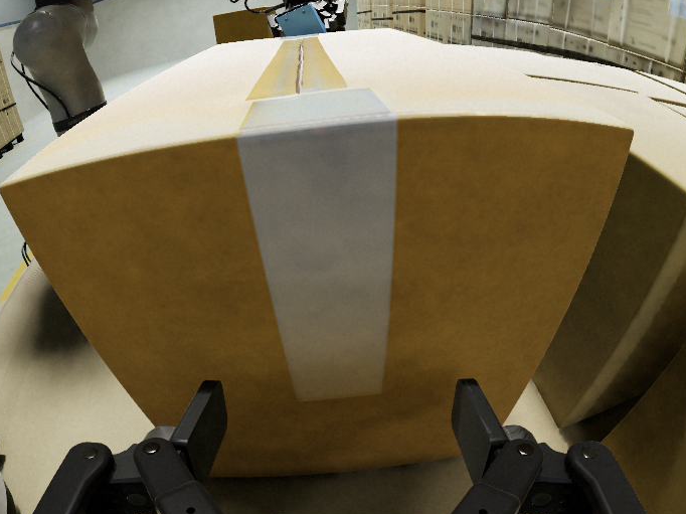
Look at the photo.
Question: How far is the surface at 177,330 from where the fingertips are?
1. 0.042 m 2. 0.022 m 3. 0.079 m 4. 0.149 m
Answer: 3

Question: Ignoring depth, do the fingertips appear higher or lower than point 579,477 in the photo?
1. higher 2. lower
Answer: 1

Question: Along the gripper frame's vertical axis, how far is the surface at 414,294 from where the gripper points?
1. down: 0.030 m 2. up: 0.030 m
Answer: 2

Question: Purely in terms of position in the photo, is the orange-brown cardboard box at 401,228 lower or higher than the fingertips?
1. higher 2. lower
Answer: 1

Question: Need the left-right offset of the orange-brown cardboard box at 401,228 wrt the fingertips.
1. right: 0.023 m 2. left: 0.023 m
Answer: 1

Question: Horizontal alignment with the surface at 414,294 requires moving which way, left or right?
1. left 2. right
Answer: 2

